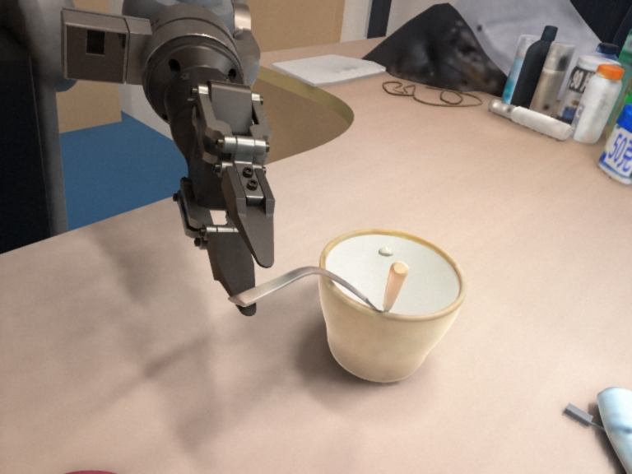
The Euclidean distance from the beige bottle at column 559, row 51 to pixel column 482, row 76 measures 16.7 cm.
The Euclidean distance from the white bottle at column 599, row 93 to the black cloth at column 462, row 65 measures 26.9 cm.
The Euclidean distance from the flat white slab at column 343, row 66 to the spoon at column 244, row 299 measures 82.4 cm.
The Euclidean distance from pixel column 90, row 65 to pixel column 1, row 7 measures 27.1 cm.
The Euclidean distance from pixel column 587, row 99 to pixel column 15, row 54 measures 74.3 cm.
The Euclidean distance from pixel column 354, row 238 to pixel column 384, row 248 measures 2.6 cm.
